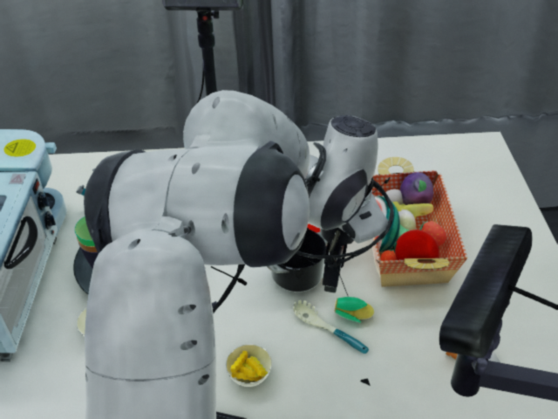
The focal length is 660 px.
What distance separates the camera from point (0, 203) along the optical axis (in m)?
1.323

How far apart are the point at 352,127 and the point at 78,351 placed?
683 mm

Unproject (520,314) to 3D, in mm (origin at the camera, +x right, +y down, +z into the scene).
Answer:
(473, 206, 1303)

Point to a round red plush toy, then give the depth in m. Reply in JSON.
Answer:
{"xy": [423, 249], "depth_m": 1.287}

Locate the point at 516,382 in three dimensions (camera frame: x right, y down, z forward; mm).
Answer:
(239, 174, 666)

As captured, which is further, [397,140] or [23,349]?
[397,140]

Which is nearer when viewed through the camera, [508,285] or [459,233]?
[508,285]

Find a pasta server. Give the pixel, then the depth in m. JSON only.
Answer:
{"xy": [301, 308], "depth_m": 1.313}

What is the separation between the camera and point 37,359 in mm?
1248

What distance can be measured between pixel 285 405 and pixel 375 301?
0.961ft

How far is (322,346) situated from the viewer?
1.258 meters

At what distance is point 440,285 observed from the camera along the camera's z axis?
1359 mm

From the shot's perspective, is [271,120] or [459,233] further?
[459,233]

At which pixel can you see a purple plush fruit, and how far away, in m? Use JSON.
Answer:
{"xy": [420, 192], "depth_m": 1.412}

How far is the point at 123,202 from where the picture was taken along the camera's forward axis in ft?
1.959

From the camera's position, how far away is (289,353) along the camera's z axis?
49.12 inches

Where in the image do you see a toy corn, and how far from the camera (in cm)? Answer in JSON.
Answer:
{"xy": [354, 313], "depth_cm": 127.6}

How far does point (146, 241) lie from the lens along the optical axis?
0.537 metres

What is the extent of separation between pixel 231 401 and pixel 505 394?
0.485 m

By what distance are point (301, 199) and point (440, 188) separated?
91.9 centimetres

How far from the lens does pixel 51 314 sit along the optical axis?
52.13 inches
